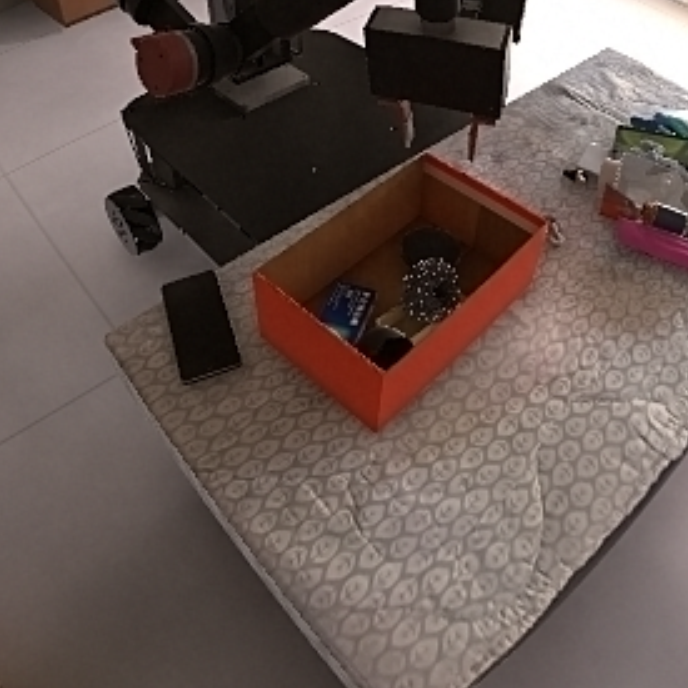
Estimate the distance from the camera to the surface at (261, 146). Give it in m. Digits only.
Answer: 1.150
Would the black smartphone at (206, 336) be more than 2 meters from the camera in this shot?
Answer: No.
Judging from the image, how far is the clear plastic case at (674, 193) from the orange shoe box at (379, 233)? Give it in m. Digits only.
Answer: 0.448
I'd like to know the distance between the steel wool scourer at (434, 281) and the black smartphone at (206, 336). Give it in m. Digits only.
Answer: 0.267
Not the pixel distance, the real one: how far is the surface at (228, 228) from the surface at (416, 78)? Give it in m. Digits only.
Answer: 0.713
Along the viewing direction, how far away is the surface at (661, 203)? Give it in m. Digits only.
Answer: 0.847
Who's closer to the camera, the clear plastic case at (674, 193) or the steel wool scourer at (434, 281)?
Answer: steel wool scourer
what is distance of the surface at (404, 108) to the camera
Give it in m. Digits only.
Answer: 0.681
